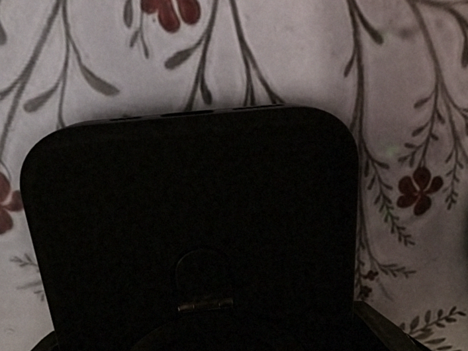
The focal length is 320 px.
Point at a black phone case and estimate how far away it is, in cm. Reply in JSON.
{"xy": [243, 223], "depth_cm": 7.2}
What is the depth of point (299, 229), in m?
0.073
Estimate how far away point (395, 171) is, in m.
0.092
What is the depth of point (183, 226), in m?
0.071
